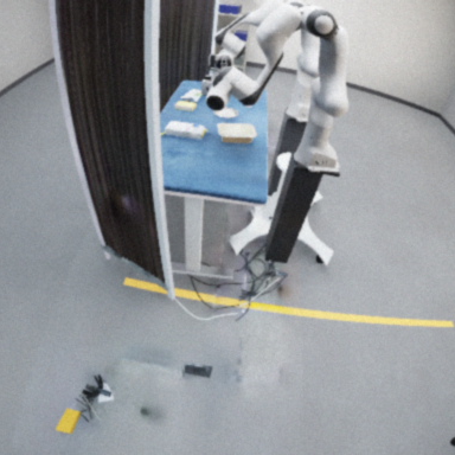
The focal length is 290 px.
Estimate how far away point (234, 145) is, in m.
1.330
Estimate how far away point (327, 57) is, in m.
0.915
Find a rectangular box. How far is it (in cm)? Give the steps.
Position in the image: (235, 129)
Edge pixels: (219, 133), (255, 133)
Size in pixels = 255 − 219 = 36 px
Physical size ≈ 17.8 cm
Depth = focal length × physical size / size in pixels = 290 × 17.8 / 36 = 143.4 cm
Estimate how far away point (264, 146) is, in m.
1.358
